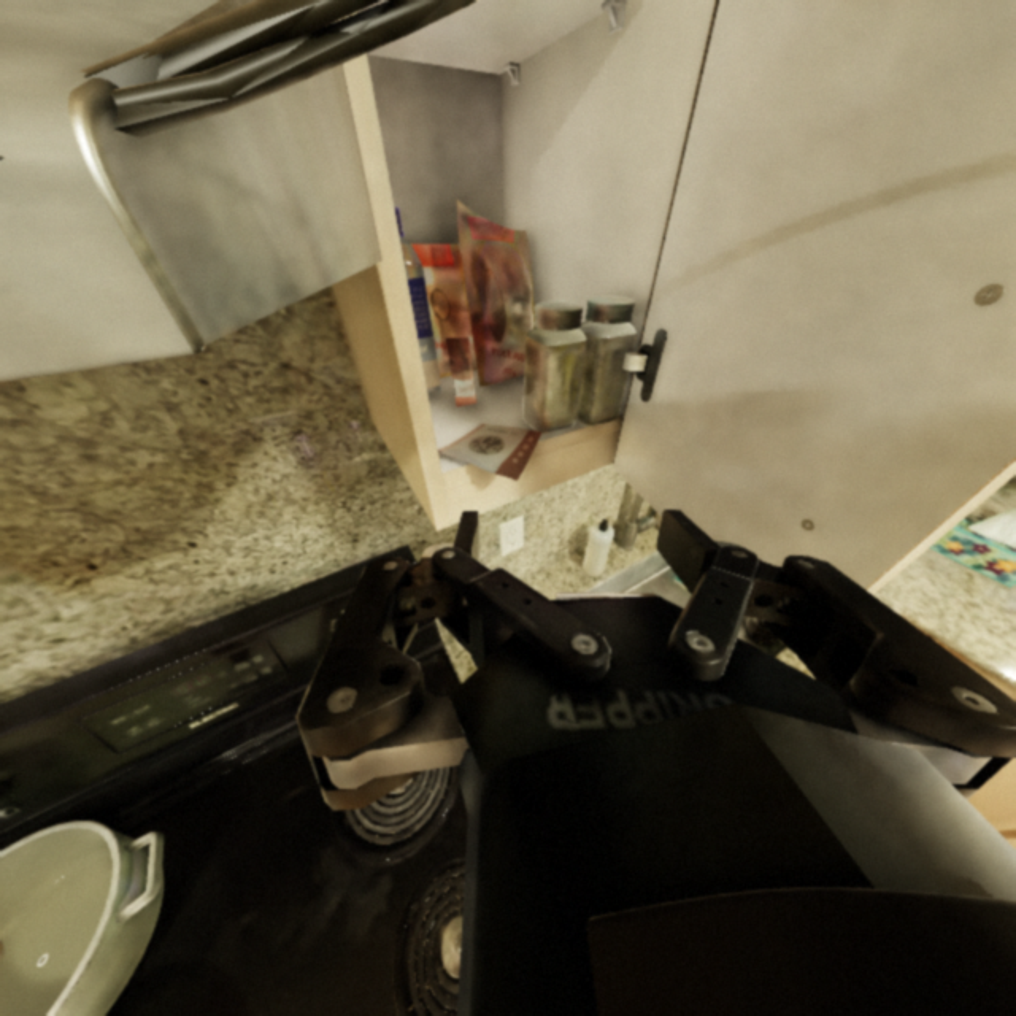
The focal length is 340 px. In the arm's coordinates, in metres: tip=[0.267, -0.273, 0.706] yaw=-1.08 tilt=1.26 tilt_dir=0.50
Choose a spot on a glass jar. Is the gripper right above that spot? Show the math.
Glass jar: at (543, 413)
Where the gripper would land: (529, 791)
Error right in the picture ≈ 0.007 m
Error up in the picture ≈ 0.196 m
Picture right, in the arm's axes = (cos(yaw), sin(yaw)) = (cos(-1.08), sin(-1.08)) = (0.471, -0.882)
Picture up, in the arm's axes = (-sin(yaw), cos(yaw)) = (0.882, 0.471)
Move = error right · picture right + error up · picture up = 0.007 · (0.471, -0.882) + 0.196 · (0.882, 0.471) = (0.176, 0.086) m
New position = tip + move = (0.267, -0.273) + (0.176, 0.086) = (0.443, -0.187) m
Distance to move = √(0.176² + 0.086²) = 0.196 m
Lined up (within 0.02 m)? 0.196 ≥ 0.02, so no
